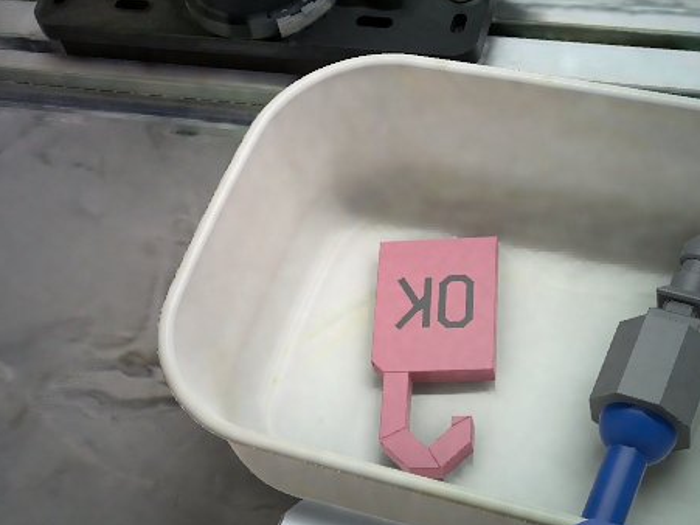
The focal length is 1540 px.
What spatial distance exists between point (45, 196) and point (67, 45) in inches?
3.26

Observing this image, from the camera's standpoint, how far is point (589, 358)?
0.544 metres

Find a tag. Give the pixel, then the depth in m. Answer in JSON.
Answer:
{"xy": [453, 305], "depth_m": 0.556}

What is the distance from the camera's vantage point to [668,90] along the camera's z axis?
0.612 m

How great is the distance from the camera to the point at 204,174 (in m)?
0.628

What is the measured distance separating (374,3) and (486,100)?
0.357 ft

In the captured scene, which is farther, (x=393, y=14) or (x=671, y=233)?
(x=393, y=14)

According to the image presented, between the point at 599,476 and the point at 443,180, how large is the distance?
14.7 centimetres

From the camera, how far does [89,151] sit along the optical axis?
2.123 feet

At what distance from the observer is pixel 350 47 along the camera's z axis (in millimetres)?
627

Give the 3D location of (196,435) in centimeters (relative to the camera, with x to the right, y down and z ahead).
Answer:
(-5.6, 6.3, 55.9)

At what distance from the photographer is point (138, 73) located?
2.198 ft

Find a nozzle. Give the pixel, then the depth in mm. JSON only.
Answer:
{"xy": [668, 389], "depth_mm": 493}

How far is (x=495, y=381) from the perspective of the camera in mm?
546

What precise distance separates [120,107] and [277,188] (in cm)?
13.7

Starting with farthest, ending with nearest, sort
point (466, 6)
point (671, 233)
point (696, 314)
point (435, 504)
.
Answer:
1. point (466, 6)
2. point (671, 233)
3. point (696, 314)
4. point (435, 504)

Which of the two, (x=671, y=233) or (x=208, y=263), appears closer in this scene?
(x=208, y=263)

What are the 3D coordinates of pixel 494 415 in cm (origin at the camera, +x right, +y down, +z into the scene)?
(5.1, 5.4, 53.8)

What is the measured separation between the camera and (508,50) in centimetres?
63.8
